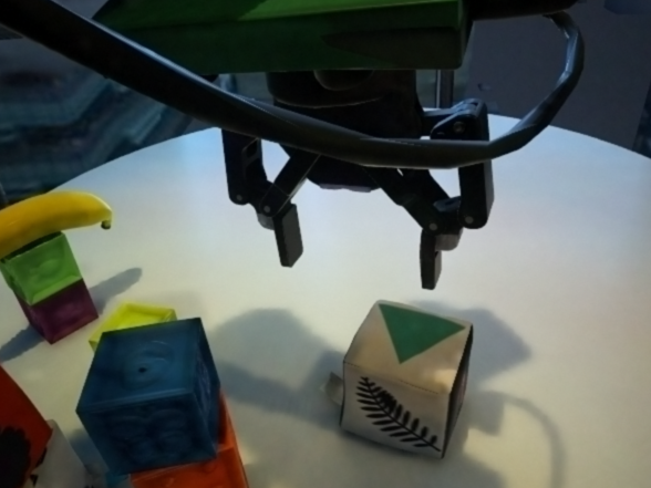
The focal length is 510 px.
nearer the camera, the dark blue block located at (x=127, y=388) or the yellow banana located at (x=59, y=210): dark blue block
nearer the camera, the point at (x=66, y=423) or the maroon block located at (x=63, y=321): point at (x=66, y=423)
nearer the camera, the point at (x=276, y=467) or the point at (x=348, y=132): point at (x=348, y=132)
nearer the camera, the point at (x=329, y=133) or the point at (x=88, y=199): point at (x=329, y=133)
